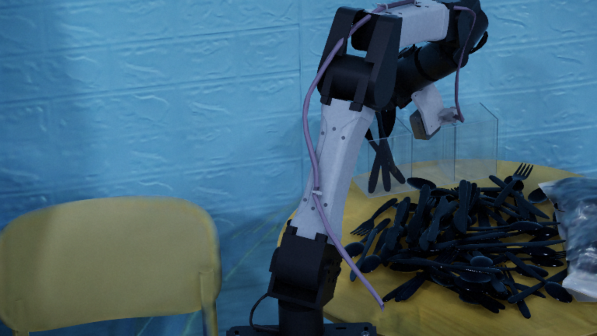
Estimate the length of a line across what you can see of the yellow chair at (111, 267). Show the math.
Physical span: about 19.2 cm
Edges: (111, 196), (111, 319)
Apparent span = 319 - 196 = 123 px
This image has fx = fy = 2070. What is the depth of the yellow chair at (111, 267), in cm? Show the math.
Depth = focal length * physical span / apparent span = 2070 * 19.2 / 123 = 323.1 cm
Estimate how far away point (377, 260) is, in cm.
306.2
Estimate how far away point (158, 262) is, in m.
3.209
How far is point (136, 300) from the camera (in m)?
3.221
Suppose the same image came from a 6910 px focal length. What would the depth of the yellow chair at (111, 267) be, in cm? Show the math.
Depth = focal length * physical span / apparent span = 6910 * 19.2 / 123 = 1078.6 cm
